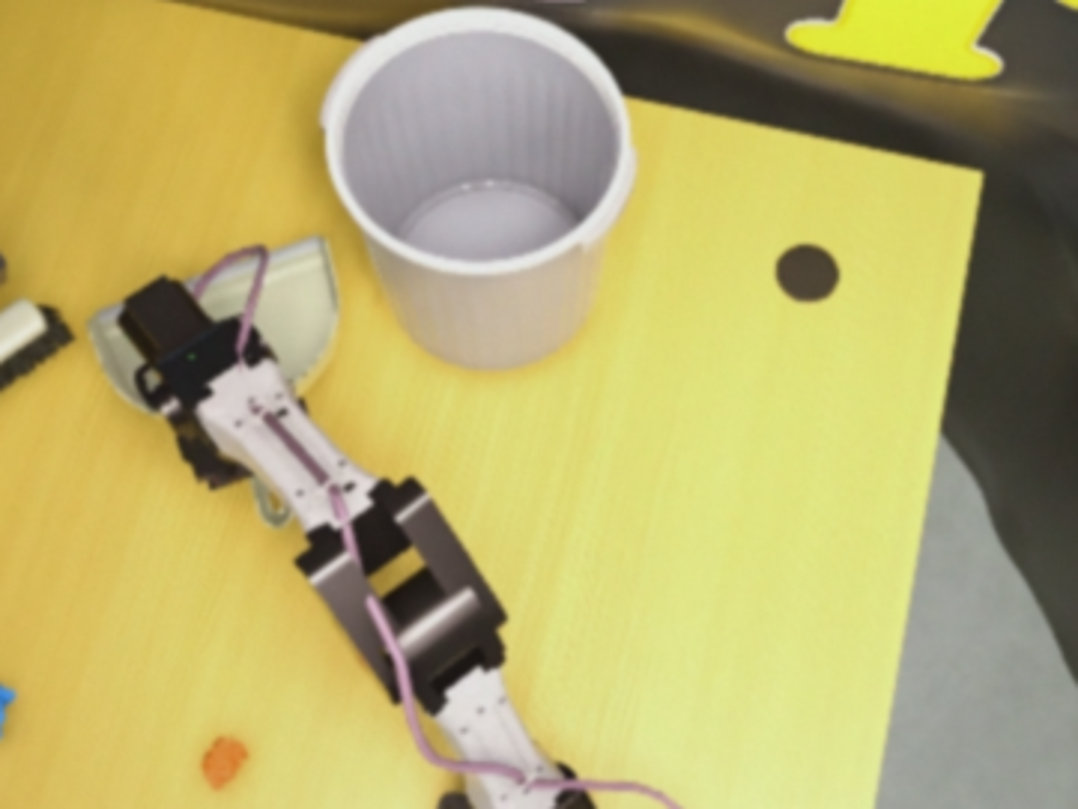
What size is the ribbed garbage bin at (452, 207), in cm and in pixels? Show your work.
Real size ≈ 31.0 cm
Opposite edges: (421, 15), (567, 339)
Apparent size = sqrt((567 - 421)^2 + (339 - 15)^2) = 355 px
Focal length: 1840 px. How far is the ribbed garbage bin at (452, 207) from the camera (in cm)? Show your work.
Depth = focal length * real size / apparent size = 1840 * 31.0 / 355 = 160.7 cm
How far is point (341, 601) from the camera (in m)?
1.134
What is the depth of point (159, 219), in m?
1.694
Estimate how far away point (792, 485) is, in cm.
164.4
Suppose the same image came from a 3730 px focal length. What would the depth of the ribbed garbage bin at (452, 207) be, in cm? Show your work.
Depth = focal length * real size / apparent size = 3730 * 31.0 / 355 = 325.7 cm
